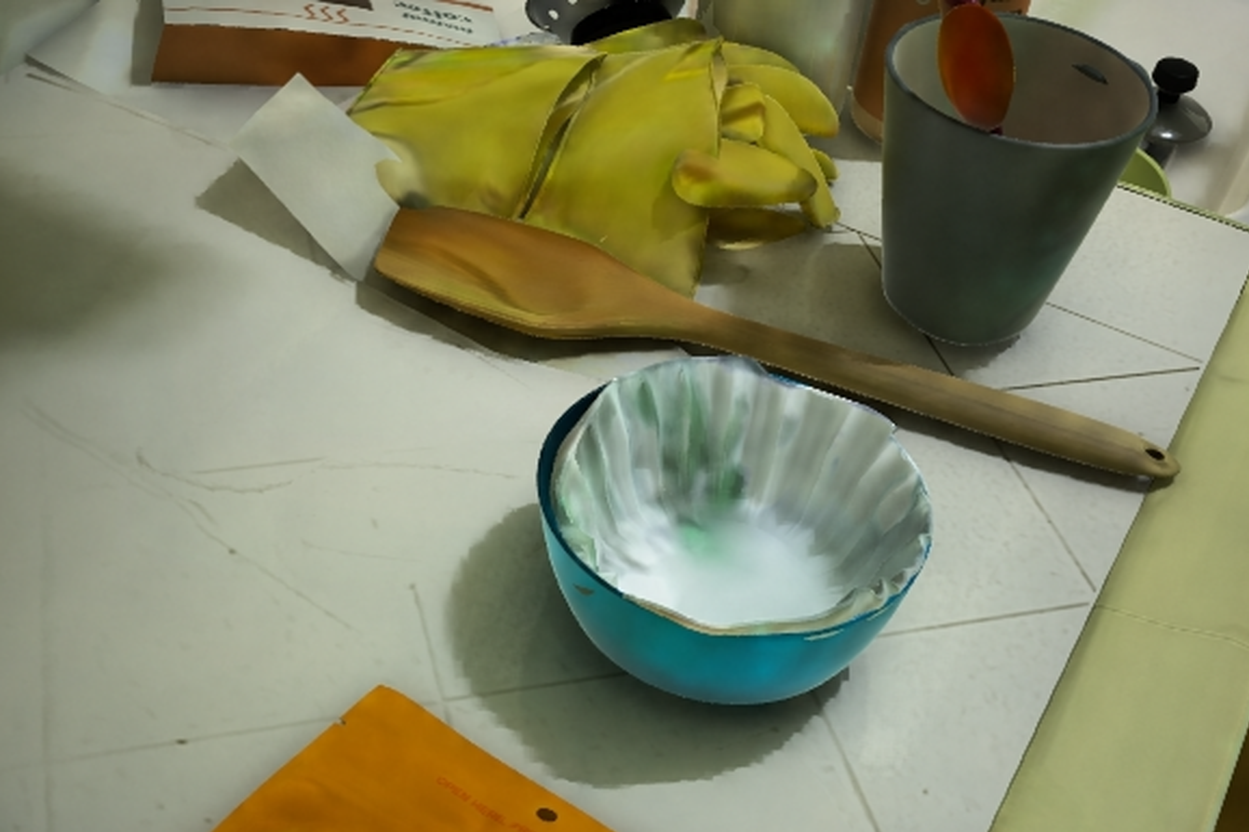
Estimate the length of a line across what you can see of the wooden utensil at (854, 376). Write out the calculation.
Real size ~ 30.4 cm
Endpoints: (384, 235), (1177, 473)
Apparent size = sqrt((1177 - 384)**2 + (473 - 235)**2) = 828 px
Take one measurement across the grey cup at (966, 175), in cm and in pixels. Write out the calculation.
Real size ~ 12.2 cm
Endpoints: (891, 306), (1054, 24)
Apparent size = sqrt((1054 - 891)**2 + (306 - 24)**2) = 326 px
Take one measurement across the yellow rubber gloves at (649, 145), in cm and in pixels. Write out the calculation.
Real size ~ 20.1 cm
Endpoints: (387, 61), (836, 205)
Apparent size = sqrt((836 - 387)**2 + (205 - 61)**2) = 472 px
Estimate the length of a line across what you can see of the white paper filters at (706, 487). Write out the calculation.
Real size ~ 11.1 cm
Endpoints: (570, 430), (918, 576)
Apparent size = sqrt((918 - 570)**2 + (576 - 430)**2) = 377 px
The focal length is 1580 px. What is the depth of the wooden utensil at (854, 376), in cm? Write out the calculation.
Distance from the camera = focal length * real size / apparent size = 1580 * 30.4 / 828 = 58.0 cm
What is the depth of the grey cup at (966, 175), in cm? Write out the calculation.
Distance from the camera = focal length * real size / apparent size = 1580 * 12.2 / 326 = 59.1 cm
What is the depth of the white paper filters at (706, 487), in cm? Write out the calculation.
Distance from the camera = focal length * real size / apparent size = 1580 * 11.1 / 377 = 46.5 cm
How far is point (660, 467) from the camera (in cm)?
51.1
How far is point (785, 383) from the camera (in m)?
0.507
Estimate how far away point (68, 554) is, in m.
0.486
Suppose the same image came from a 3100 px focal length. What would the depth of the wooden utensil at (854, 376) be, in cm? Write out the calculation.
Distance from the camera = focal length * real size / apparent size = 3100 * 30.4 / 828 = 113.8 cm
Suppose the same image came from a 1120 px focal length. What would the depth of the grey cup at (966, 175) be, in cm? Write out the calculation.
Distance from the camera = focal length * real size / apparent size = 1120 * 12.2 / 326 = 41.9 cm
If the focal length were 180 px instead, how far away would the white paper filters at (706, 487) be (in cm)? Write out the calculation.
Distance from the camera = focal length * real size / apparent size = 180 * 11.1 / 377 = 5.3 cm
